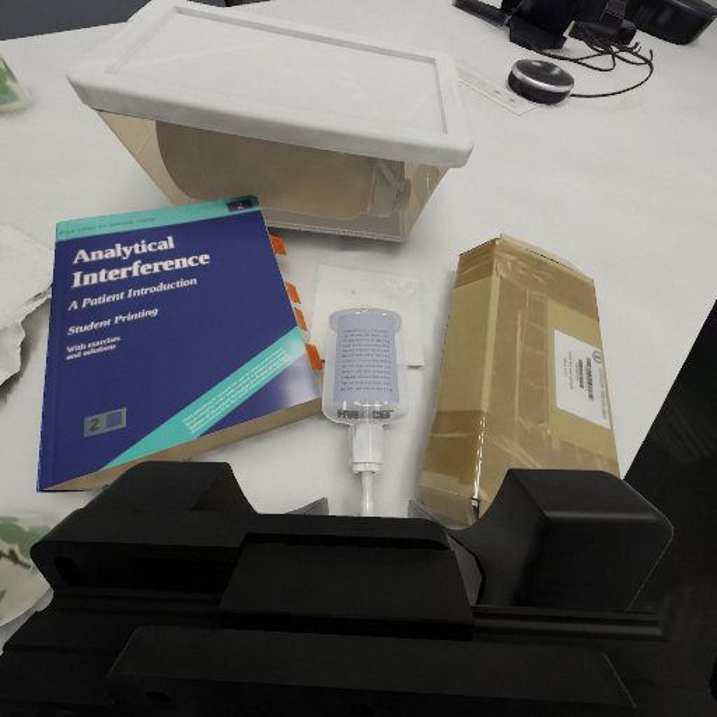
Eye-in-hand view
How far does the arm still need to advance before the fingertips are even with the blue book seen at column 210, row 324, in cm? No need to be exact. approx. 10 cm
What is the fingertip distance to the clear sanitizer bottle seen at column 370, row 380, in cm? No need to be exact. approx. 9 cm
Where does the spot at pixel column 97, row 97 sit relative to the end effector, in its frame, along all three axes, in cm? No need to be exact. left: 21 cm, then up: 25 cm, then forward: 14 cm
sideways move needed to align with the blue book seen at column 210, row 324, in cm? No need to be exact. left: 13 cm
